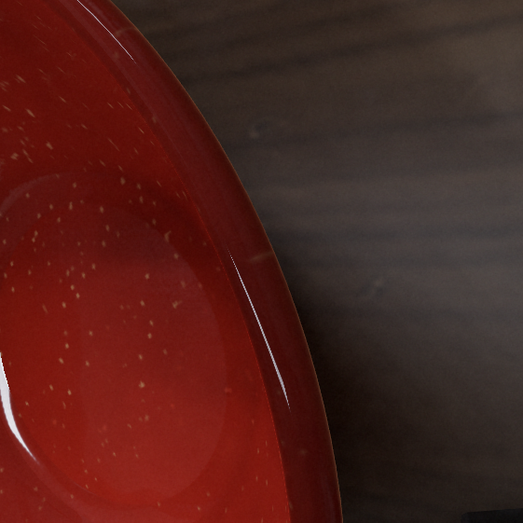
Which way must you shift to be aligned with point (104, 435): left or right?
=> Left, I think.
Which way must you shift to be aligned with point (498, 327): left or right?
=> Right, I think.
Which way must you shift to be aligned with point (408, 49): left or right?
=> Right, I think.
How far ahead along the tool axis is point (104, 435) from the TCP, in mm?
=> 67 mm.
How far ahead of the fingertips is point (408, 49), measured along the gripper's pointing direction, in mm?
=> About 31 mm.
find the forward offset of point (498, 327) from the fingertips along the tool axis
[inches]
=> Point (498, 327) is 1 in ahead.
